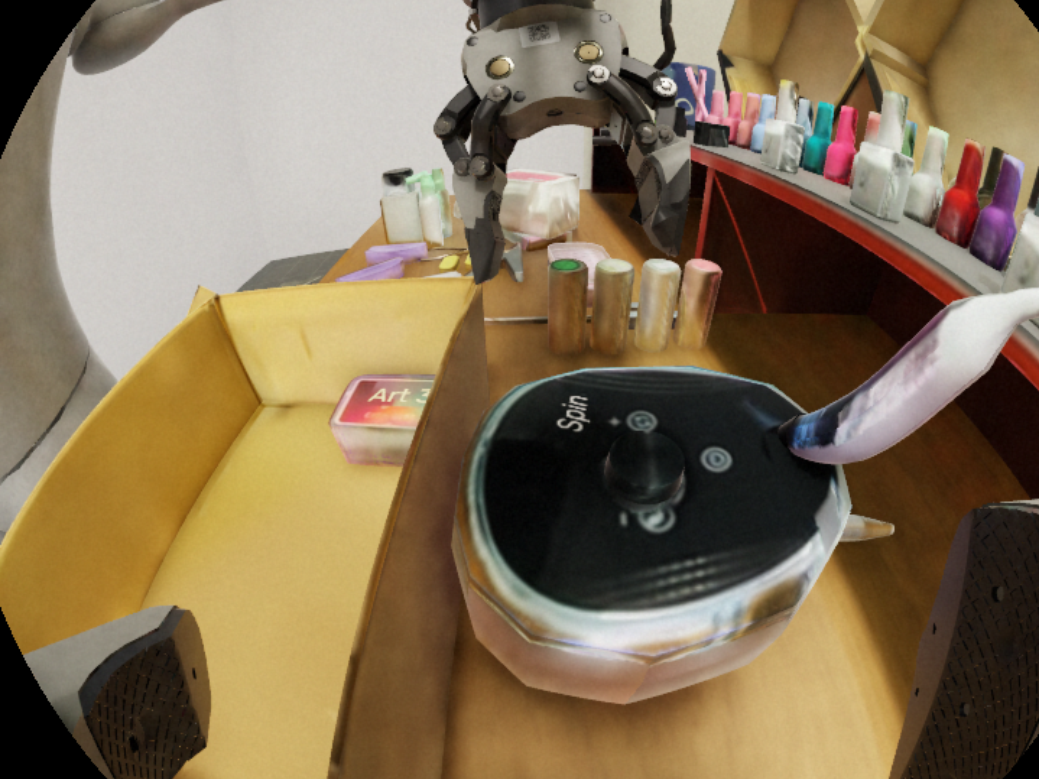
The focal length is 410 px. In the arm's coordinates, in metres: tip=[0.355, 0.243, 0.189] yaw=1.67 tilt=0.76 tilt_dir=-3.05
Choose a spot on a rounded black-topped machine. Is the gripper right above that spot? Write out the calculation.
Rounded black-topped machine: pixel (695, 536)
Going straight down, the gripper lands at: (557, 722)
Error right in the image ≈ 0.042 m
Error up in the image ≈ 0.047 m
Image right, in the arm's axes = (cos(yaw), sin(yaw)) = (cos(1.67), sin(1.67)) = (-0.099, 0.995)
Image up, in the arm's axes = (-sin(yaw), cos(yaw)) = (-0.995, -0.099)
Move = error right × image right + error up × image up = 0.042 × (-0.099, 0.995) + 0.047 × (-0.995, -0.099) = (-0.051, 0.037) m
New position = tip + move = (0.355, 0.243) + (-0.051, 0.037) = (0.304, 0.280) m
Length of the move = √((-0.051)² + 0.037²) = 0.063 m
Lined up (within 0.02 m)? 0.063 ≥ 0.02, so no
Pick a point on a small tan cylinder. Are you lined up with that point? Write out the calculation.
Small tan cylinder: pixel (613, 324)
Going straight down, the gripper lands at: (557, 722)
Error right in the image ≈ 0.046 m
Error up in the image ≈ 0.281 m
Image right, in the arm's axes = (cos(yaw), sin(yaw)) = (cos(1.67), sin(1.67)) = (-0.099, 0.995)
Image up, in the arm's axes = (-sin(yaw), cos(yaw)) = (-0.995, -0.099)
Move = error right × image right + error up × image up = 0.046 × (-0.099, 0.995) + 0.281 × (-0.995, -0.099) = (-0.284, 0.018) m
New position = tip + move = (0.355, 0.243) + (-0.284, 0.018) = (0.071, 0.261) m
Length of the move = √((-0.284)² + 0.018²) = 0.285 m
Lined up (within 0.02 m)? 0.285 ≥ 0.02, so no
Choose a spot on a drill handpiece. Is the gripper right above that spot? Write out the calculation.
Drill handpiece: pixel (899, 401)
Going straight down, the gripper lands at: (557, 722)
Error right in the image ≈ 0.096 m
Error up in the image ≈ 0.052 m
Image right, in the arm's axes = (cos(yaw), sin(yaw)) = (cos(1.67), sin(1.67)) = (-0.099, 0.995)
Image up, in the arm's axes = (-sin(yaw), cos(yaw)) = (-0.995, -0.099)
Move = error right × image right + error up × image up = 0.096 × (-0.099, 0.995) + 0.052 × (-0.995, -0.099) = (-0.061, 0.090) m
New position = tip + move = (0.355, 0.243) + (-0.061, 0.090) = (0.294, 0.333) m
Length of the move = √((-0.061)² + 0.090²) = 0.109 m
Lined up (within 0.02 m)? 0.109 ≥ 0.02, so no
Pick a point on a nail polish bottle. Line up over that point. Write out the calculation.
Nail polish bottle: pixel (958, 204)
Going straight down, the gripper lands at: (557, 722)
Error right in the image ≈ 0.257 m
Error up in the image ≈ 0.179 m
Image right, in the arm's axes = (cos(yaw), sin(yaw)) = (cos(1.67), sin(1.67)) = (-0.099, 0.995)
Image up, in the arm's axes = (-sin(yaw), cos(yaw)) = (-0.995, -0.099)
Move = error right × image right + error up × image up = 0.257 × (-0.099, 0.995) + 0.179 × (-0.995, -0.099) = (-0.204, 0.238) m
New position = tip + move = (0.355, 0.243) + (-0.204, 0.238) = (0.151, 0.481) m
Length of the move = √((-0.204)² + 0.238²) = 0.313 m
Lined up before moving (within 0.02 m)? 0.313 ≥ 0.02, so no
